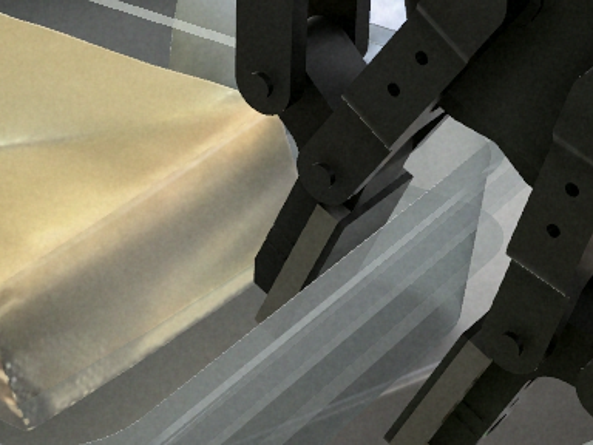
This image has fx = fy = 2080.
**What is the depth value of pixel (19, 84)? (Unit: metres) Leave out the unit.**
0.448

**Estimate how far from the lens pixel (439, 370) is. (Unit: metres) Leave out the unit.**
0.368

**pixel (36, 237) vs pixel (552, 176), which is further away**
pixel (36, 237)

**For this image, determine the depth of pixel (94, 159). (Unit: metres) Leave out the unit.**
0.418

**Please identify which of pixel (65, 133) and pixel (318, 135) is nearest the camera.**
pixel (318, 135)

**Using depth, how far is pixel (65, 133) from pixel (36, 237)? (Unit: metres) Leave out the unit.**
0.038

